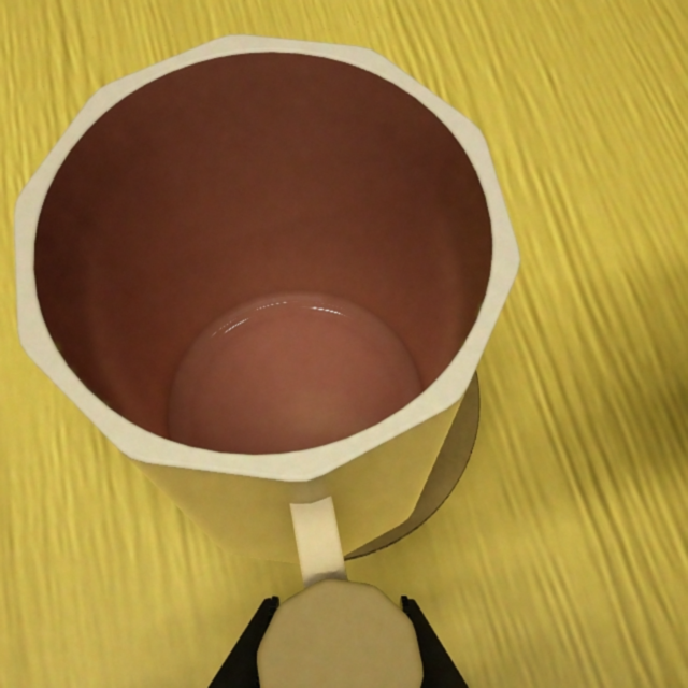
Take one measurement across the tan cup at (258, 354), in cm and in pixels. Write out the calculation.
Physical span ≈ 7.0 cm
Edge pixels: (16, 297), (460, 402)
Span in the image = sqrt((460 - 16)^2 + (402 - 297)^2) = 456 px
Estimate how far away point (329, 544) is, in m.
0.127
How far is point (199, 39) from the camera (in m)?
0.301
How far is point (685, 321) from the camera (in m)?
0.257
